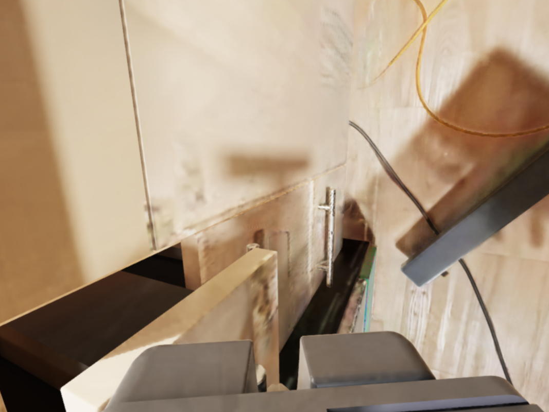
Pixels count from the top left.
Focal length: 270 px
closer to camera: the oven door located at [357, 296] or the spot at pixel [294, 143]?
the spot at pixel [294, 143]

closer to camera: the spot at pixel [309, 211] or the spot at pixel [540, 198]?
the spot at pixel [309, 211]

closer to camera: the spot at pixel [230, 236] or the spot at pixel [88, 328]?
the spot at pixel [88, 328]

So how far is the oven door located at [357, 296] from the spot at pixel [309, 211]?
about 23.3 centimeters

